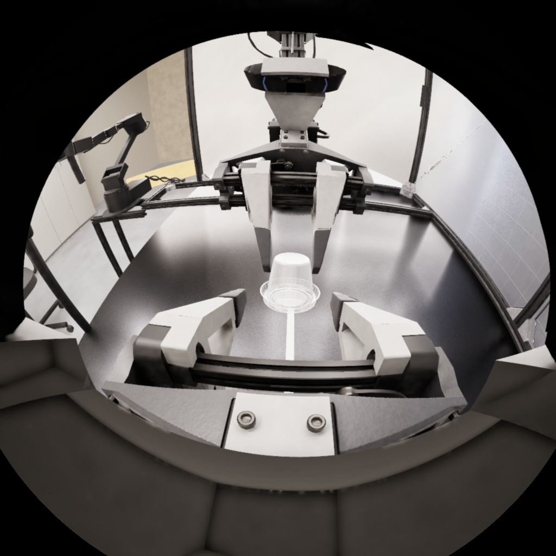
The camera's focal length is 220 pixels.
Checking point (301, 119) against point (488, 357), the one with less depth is point (301, 119).
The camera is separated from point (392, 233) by 18.2 inches.
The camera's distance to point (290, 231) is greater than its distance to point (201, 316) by 14.4 inches.
